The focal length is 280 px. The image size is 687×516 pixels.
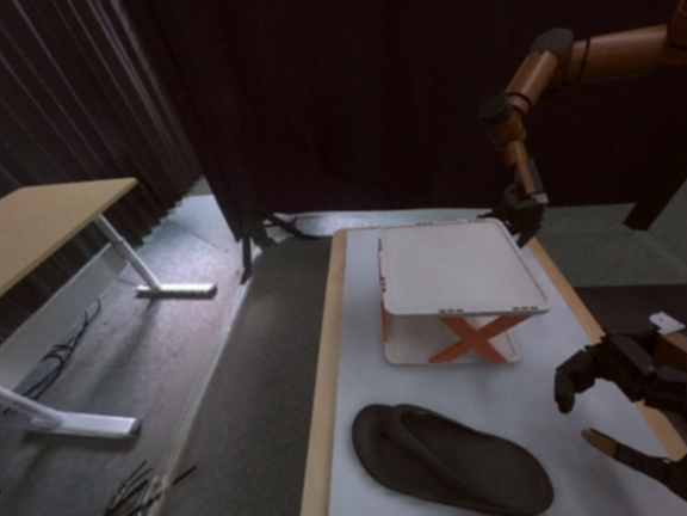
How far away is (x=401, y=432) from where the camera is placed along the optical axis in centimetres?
42.1

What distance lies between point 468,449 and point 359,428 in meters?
0.168

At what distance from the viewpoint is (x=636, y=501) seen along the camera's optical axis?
38.4 cm

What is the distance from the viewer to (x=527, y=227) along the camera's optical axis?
67.6 cm

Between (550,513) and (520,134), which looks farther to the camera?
(520,134)

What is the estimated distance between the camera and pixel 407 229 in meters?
0.605

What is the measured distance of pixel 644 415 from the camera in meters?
0.470

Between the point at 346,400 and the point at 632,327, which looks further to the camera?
the point at 346,400

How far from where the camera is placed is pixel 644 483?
1.298 feet

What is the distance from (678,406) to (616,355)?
0.063 meters

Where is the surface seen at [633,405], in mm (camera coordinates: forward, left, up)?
(466, -490, -247)

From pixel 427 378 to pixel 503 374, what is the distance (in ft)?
0.464

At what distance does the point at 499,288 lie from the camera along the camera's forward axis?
0.463 m

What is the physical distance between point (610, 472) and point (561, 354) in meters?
0.188

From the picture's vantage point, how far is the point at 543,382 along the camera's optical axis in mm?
508

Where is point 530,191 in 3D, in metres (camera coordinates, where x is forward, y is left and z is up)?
(0.638, -0.432, 0.150)

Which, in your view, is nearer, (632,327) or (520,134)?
(632,327)
